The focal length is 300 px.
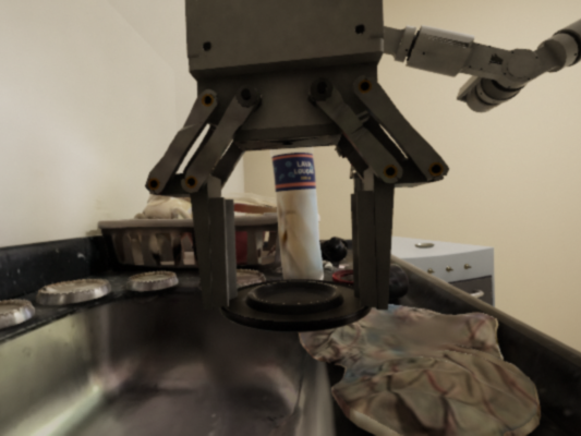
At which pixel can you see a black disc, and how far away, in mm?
[280,311], 138 mm

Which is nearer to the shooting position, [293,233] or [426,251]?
[293,233]

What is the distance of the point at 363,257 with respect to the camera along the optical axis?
142 mm

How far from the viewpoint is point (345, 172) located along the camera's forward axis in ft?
6.185

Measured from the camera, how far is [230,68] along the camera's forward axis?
136mm

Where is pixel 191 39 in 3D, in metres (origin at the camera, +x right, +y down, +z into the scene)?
(-0.047, -0.084, 0.136)

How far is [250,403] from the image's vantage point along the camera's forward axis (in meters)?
0.354

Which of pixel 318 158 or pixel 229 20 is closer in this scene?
pixel 229 20

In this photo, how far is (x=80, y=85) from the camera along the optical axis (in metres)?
0.518

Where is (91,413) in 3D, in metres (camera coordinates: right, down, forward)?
(-0.225, 0.221, 0.319)

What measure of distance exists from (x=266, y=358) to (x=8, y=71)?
0.529 meters

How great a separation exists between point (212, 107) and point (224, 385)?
1.179 ft

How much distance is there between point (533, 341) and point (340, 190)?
5.695ft

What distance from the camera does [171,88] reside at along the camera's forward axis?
35.27 inches

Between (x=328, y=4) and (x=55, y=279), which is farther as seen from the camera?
(x=55, y=279)

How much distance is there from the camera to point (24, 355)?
0.869ft

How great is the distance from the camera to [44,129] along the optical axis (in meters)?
0.440

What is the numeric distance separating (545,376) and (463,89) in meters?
0.671
